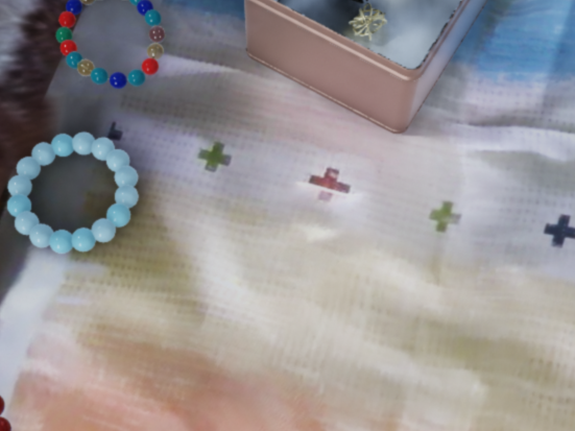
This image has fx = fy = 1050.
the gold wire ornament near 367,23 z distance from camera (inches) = 23.0
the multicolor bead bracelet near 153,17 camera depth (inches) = 23.4
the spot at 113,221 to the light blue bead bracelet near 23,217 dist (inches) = 1.8
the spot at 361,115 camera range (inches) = 22.7
